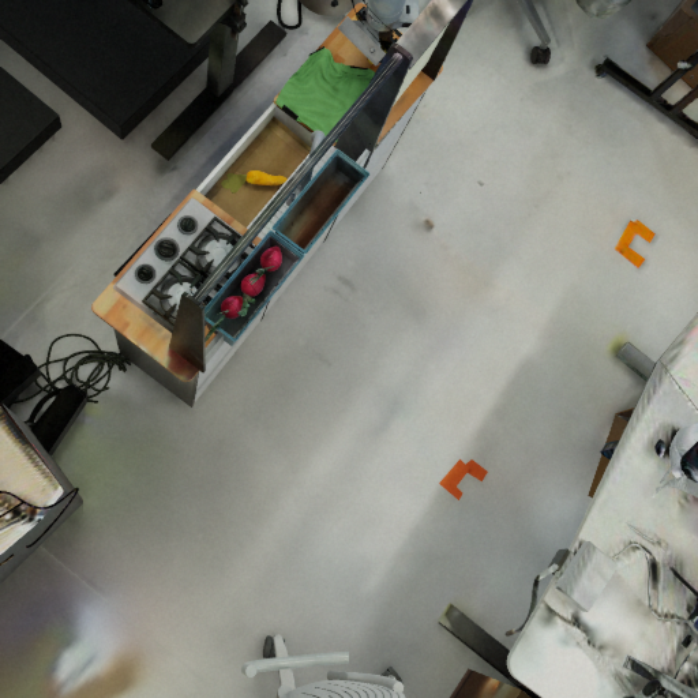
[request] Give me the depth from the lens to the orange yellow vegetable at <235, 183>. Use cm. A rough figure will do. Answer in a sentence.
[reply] The orange yellow vegetable at <235, 183> is at a depth of 226 cm.
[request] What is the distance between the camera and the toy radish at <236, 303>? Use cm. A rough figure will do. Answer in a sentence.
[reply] The toy radish at <236, 303> sits 194 cm from the camera.
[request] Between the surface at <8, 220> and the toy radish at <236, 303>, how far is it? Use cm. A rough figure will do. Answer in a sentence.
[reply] Taking depth into account, the toy radish at <236, 303> and the surface at <8, 220> are 107 cm apart.
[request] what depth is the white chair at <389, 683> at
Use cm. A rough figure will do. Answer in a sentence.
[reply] In camera coordinates, the white chair at <389, 683> has a depth of 192 cm.
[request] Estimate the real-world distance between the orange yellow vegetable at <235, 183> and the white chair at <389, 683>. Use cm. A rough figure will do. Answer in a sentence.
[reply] Measured in 3D, the distance from the orange yellow vegetable at <235, 183> to the white chair at <389, 683> is 128 cm.
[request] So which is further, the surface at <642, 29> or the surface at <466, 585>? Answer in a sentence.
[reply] Between the surface at <642, 29> and the surface at <466, 585>, the greater distance from the camera belongs to the surface at <642, 29>.
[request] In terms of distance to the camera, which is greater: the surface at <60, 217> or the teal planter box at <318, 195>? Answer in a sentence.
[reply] Measured from the camera, the farther of the surface at <60, 217> and the teal planter box at <318, 195> is the surface at <60, 217>.
